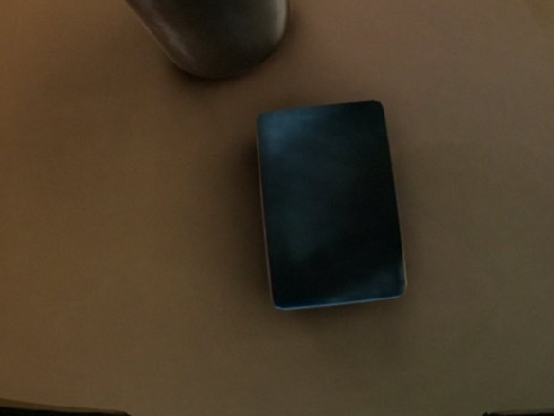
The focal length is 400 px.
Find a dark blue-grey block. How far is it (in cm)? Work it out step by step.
Pixel: (339, 243)
Endpoints: (319, 105), (340, 304)
Span in the image = sqrt((340 - 319)^2 + (304 - 105)^2) = 200 px
Real span: about 7.9 cm
Depth = focal length * real span / span in the image = 400 * 7.9 / 200 = 15.8 cm
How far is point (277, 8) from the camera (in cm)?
16.4
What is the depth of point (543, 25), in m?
0.20
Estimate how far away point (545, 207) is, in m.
0.18
